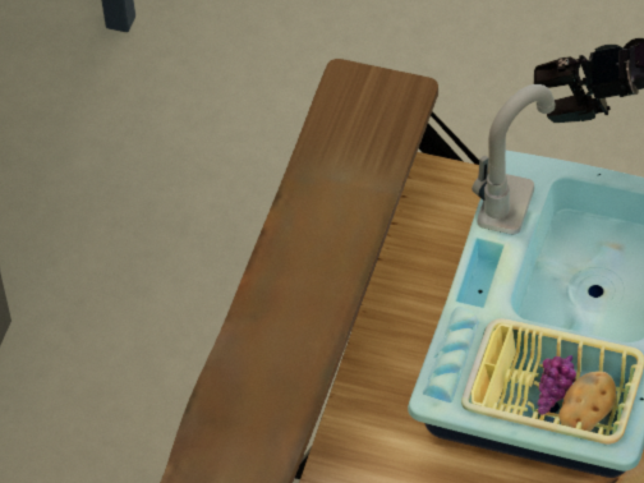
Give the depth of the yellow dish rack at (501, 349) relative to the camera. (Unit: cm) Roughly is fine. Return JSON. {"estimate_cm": 325}
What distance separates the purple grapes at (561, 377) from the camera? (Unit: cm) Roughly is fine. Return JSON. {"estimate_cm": 324}
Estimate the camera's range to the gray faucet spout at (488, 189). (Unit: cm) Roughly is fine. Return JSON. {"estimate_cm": 332}
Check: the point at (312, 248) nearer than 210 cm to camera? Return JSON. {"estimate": false}
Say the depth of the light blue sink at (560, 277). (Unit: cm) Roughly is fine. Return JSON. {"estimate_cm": 338}
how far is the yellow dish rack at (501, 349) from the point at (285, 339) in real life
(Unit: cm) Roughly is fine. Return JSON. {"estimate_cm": 24}
